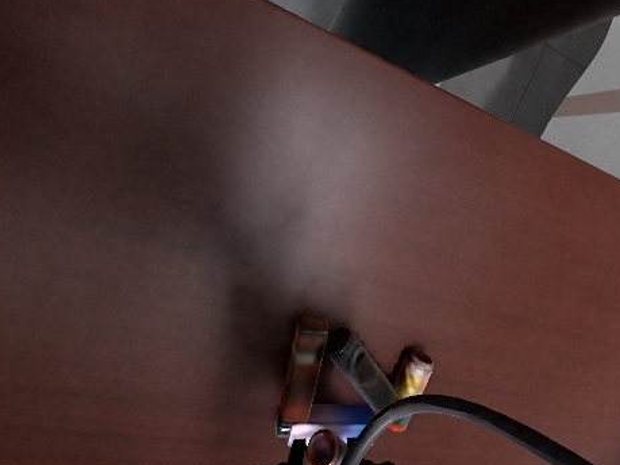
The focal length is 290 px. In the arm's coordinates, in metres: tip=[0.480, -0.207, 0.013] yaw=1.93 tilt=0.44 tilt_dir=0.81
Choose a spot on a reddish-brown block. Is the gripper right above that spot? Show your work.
Reddish-brown block: at (295, 410)
Going straight down, the gripper lands at: (325, 444)
Gap right in the picture: about -0.016 m
Gap up in the picture: about -0.008 m, after correcting for the viewing angle (in raw pixels, the point is above the landing spot)
Picture right, in the arm's axes = (cos(yaw), sin(yaw)) = (cos(1.93), sin(1.93)) = (-0.352, 0.936)
Picture up, in the arm's axes = (-sin(yaw), cos(yaw)) = (-0.936, -0.352)
Move = gap right * picture right + gap up * picture up = -0.016 * (-0.352, 0.936) + (-0.008) * (-0.936, -0.352) = (0.013, -0.012) m
Target = tip + move = (0.480, -0.207) + (0.013, -0.012) = (0.493, -0.219) m
Length of the move = sqrt(0.013^2 + (-0.012)^2) = 0.018 m
Lined up (within 0.02 m)? 0.018 < 0.02, so yes
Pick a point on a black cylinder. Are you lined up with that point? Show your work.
Black cylinder: at (372, 398)
Going straight down, the gripper lands at: (325, 444)
Gap right in the picture: about 0.040 m
Gap up in the picture: about -0.008 m, after correcting for the viewing angle (in raw pixels, the point is above the landing spot)
Picture right, in the arm's axes = (cos(yaw), sin(yaw)) = (cos(1.93), sin(1.93)) = (-0.352, 0.936)
Picture up, in the arm's axes = (-sin(yaw), cos(yaw)) = (-0.936, -0.352)
Move = gap right * picture right + gap up * picture up = 0.040 * (-0.352, 0.936) + (-0.008) * (-0.936, -0.352) = (-0.007, 0.040) m
Target = tip + move = (0.480, -0.207) + (-0.007, 0.040) = (0.473, -0.167) m
Length of the move = sqrt((-0.007)^2 + 0.040^2) = 0.041 m
Lined up (within 0.02 m)? 0.041 >= 0.02, so no
